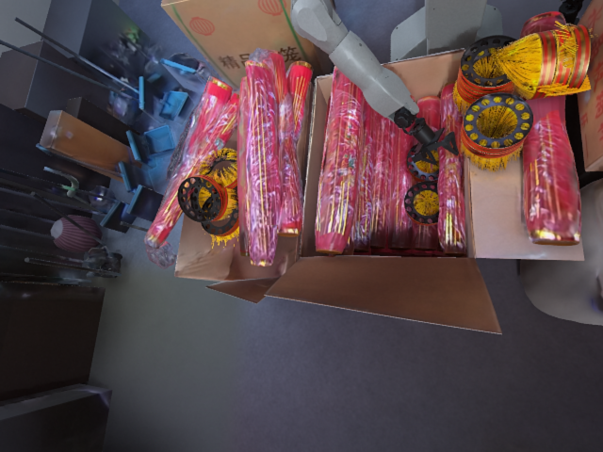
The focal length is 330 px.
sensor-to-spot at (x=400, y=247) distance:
1.21 m
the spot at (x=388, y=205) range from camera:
1.27 m
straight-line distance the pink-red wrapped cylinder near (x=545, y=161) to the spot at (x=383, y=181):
0.52 m
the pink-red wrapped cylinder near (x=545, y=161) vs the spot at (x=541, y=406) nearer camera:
the pink-red wrapped cylinder near (x=545, y=161)
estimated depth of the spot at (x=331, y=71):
2.14 m
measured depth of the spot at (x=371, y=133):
1.27 m
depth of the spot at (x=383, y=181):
1.28 m
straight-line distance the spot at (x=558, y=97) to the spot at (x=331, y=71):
1.49 m
